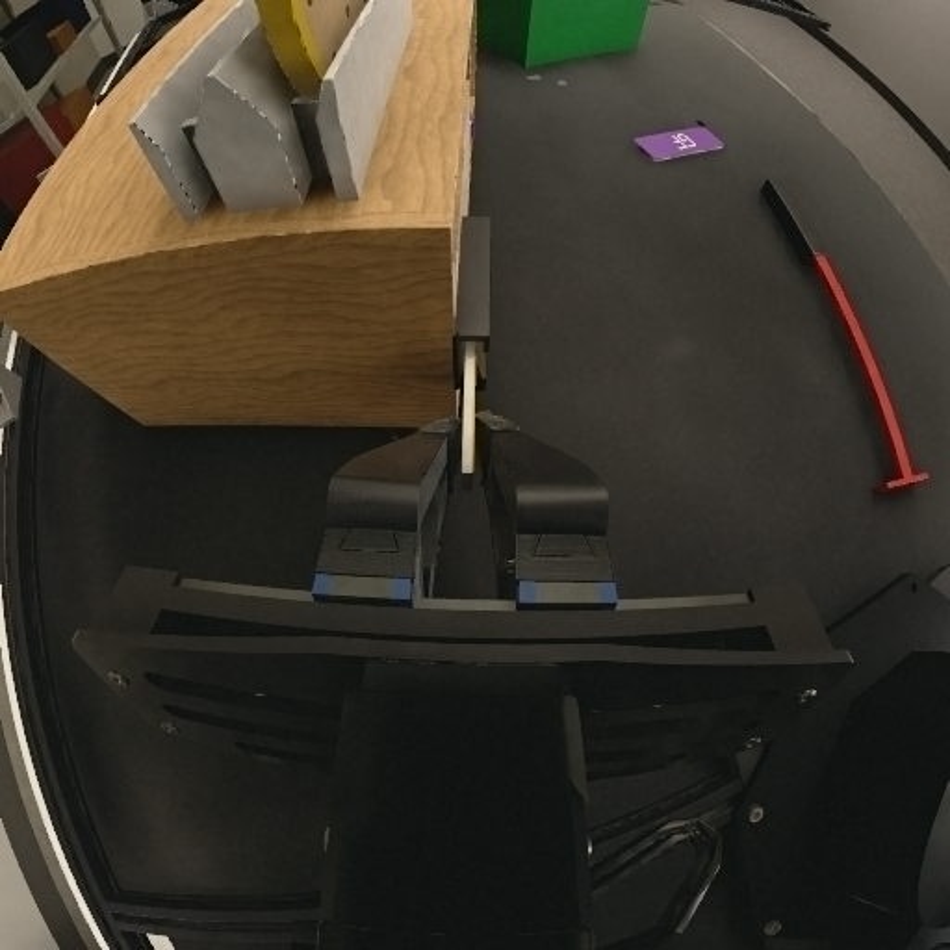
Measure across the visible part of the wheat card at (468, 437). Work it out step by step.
Actual size ≈ 4.8 cm
Edges: (467, 489), (470, 341)
Apparent size = √((470 − 467)² + (489 − 341)²) = 148 px
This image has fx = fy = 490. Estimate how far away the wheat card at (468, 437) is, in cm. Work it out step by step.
Distance = focal length × actual size ÷ apparent size = 490 × 4.8 ÷ 148 = 15.9 cm
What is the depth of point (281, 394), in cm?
18.8
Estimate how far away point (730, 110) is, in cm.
31.9
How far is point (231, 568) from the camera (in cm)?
20.3
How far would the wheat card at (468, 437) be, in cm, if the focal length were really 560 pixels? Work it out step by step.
Distance = focal length × actual size ÷ apparent size = 560 × 4.8 ÷ 148 = 18.2 cm
